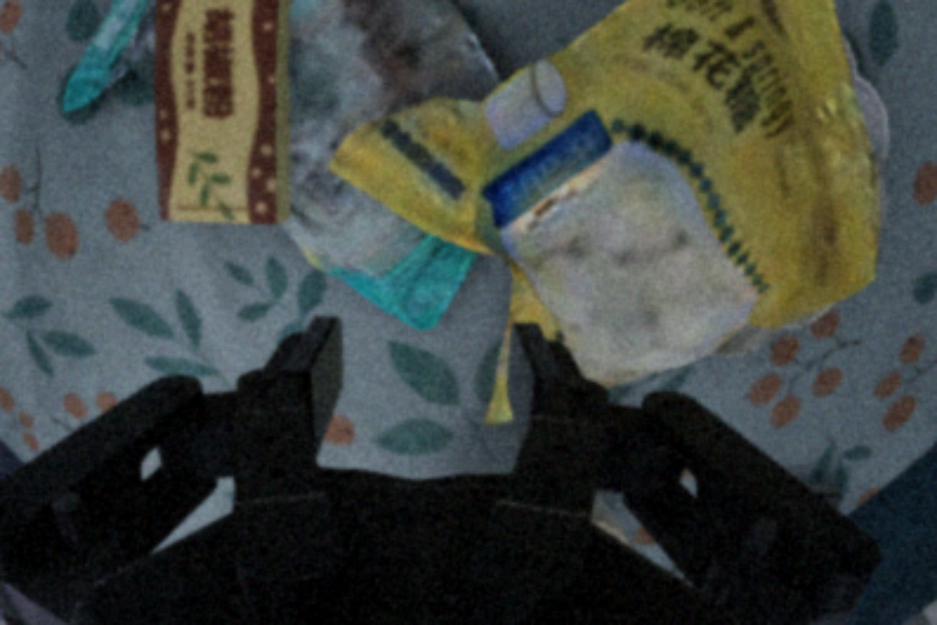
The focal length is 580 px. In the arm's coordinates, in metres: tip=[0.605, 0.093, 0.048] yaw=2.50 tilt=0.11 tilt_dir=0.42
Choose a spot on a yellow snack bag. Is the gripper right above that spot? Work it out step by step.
Yellow snack bag: at (673, 135)
Spot straight below the gripper: (446, 230)
Gap right in the image ≈ 0.083 m
Gap up in the image ≈ 0.056 m
Image right, in the arm's axes = (cos(yaw), sin(yaw)) = (cos(2.50), sin(2.50)) = (-0.801, 0.598)
Image up, in the arm's axes = (-sin(yaw), cos(yaw)) = (-0.598, -0.801)
Move = gap right × image right + gap up × image up = 0.083 × (-0.801, 0.598) + 0.056 × (-0.598, -0.801) = (-0.100, 0.005) m
New position = tip + move = (0.605, 0.093) + (-0.100, 0.005) = (0.505, 0.098) m
Length of the move = √((-0.100)² + 0.005²) = 0.100 m
Lined up (within 0.02 m)? 0.100 ≥ 0.02, so no
